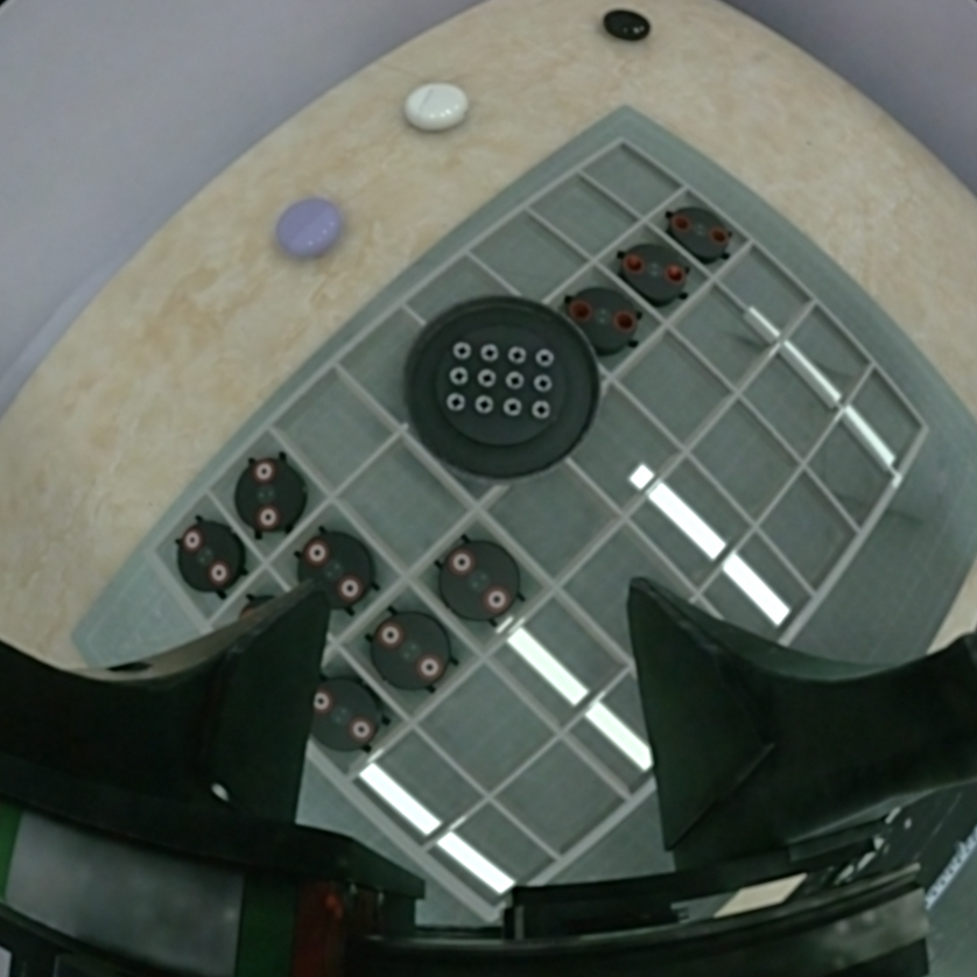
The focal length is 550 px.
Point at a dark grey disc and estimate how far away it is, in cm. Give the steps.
Position in the image: (412, 655)
Edges: (384, 681), (437, 618)
Span in the image = sqrt((437 - 384)^2 + (681 - 618)^2) = 82 px
Actual span: about 4.6 cm
Depth = focal length * actual span / span in the image = 550 * 4.6 / 82 = 30.9 cm
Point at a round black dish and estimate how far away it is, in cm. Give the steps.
Position in the image: (595, 382)
Edges: (431, 318), (570, 456)
Span in the image = sqrt((570 - 431)^2 + (456 - 318)^2) = 196 px
Actual span: about 11.1 cm
Depth = focal length * actual span / span in the image = 550 * 11.1 / 196 = 31.1 cm
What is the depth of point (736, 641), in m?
0.089
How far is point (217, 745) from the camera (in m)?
0.080
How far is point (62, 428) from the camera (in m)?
0.347
